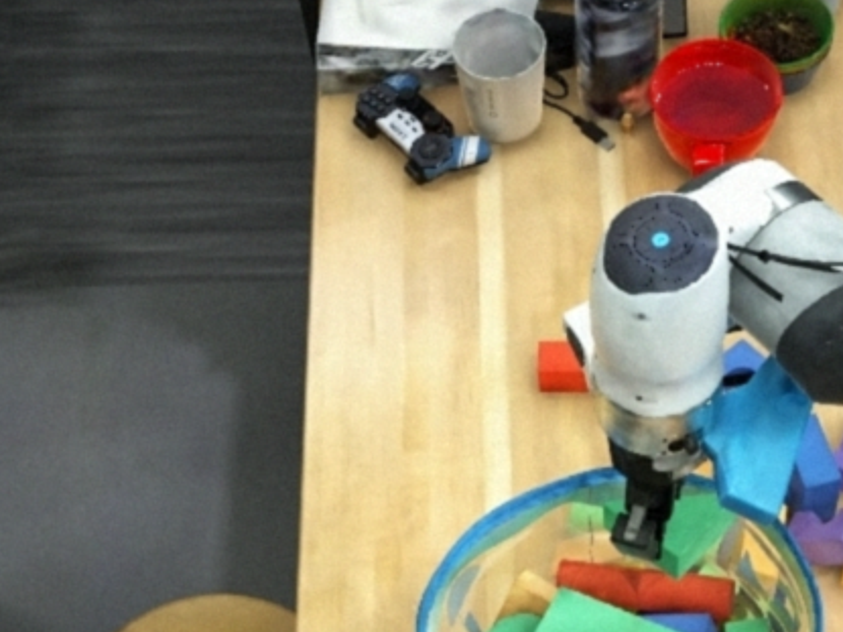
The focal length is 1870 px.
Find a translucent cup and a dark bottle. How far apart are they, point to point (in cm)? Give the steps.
Translucent cup: at (484, 70), depth ≈ 203.2 cm
Dark bottle: at (622, 39), depth ≈ 192.4 cm
Offset across the image ≈ 14.7 cm
Depth offset = 203.2 − 192.4 = 10.8 cm
Total distance = √(offset across the image² + depth offset²) = √(14.7² + 10.8²) = 18.2 cm
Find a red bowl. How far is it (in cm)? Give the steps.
Pixel: (709, 90)
Opposite edges: (654, 123), (779, 79)
Apparent size = √((779 − 654)² + (123 − 79)²) = 133 px
Physical size ≈ 14.0 cm
Distance = focal length × physical size / apparent size = 1870 × 14.0 / 133 = 196.8 cm
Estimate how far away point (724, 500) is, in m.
1.232
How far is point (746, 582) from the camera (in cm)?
158.0
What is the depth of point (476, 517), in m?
1.795
